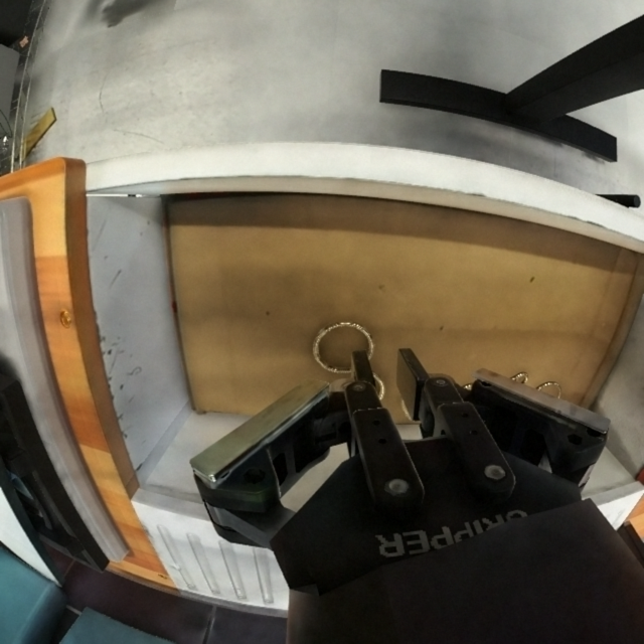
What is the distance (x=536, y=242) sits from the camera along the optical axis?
6.28 inches

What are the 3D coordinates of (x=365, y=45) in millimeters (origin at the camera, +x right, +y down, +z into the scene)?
(91, -577, 506)

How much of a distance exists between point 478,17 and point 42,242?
890 mm

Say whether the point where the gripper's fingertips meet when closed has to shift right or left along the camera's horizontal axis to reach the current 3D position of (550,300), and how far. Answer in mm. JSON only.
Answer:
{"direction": "right", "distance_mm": 119}

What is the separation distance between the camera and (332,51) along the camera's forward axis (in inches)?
20.27

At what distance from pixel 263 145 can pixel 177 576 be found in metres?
0.249

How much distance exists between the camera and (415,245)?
16.8cm

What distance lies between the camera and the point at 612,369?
0.608 feet

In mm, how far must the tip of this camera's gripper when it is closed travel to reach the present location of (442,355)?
55

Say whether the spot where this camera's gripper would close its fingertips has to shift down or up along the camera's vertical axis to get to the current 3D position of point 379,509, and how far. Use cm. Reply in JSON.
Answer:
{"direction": "down", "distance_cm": 2.1}

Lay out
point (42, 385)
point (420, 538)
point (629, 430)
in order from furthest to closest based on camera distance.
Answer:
point (629, 430) > point (42, 385) > point (420, 538)

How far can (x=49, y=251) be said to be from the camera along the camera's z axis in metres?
0.092

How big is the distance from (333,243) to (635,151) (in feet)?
3.289

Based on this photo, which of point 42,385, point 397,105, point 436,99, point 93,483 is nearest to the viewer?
point 42,385

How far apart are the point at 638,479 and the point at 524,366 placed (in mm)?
132

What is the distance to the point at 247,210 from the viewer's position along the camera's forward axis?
16.4 centimetres

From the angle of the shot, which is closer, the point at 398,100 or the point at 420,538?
the point at 420,538

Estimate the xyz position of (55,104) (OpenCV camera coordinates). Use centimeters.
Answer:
(-74.0, -60.5, 54.2)

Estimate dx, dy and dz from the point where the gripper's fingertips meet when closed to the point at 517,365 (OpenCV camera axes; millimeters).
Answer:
(110, 9, 37)

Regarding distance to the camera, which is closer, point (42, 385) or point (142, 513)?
point (42, 385)

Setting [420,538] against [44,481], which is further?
[44,481]

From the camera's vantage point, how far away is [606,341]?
183mm

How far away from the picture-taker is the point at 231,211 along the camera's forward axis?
0.164m

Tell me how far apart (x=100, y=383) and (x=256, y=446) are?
0.084m

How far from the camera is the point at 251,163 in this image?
0.306ft

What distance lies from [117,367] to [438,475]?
0.139 m

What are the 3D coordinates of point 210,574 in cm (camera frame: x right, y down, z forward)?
(-7.0, 15.9, 15.4)
